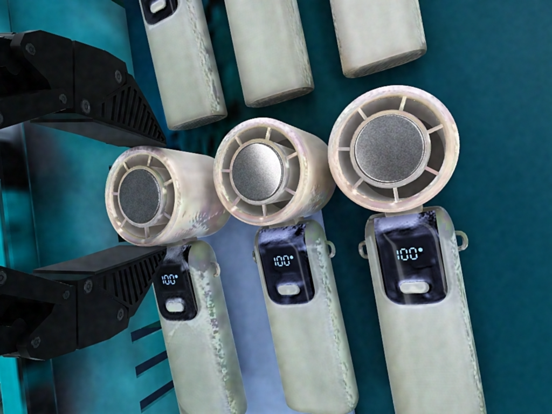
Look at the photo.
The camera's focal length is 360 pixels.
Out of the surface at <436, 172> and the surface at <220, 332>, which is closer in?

The surface at <436, 172> is closest.

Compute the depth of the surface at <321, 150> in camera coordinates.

195 mm.

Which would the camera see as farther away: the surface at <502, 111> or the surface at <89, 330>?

The surface at <502, 111> lies farther out.

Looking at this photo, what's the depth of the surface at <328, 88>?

Depth: 227 mm.

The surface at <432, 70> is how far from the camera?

201 mm, roughly.

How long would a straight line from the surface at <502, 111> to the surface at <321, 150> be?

Best guess: 96 mm.

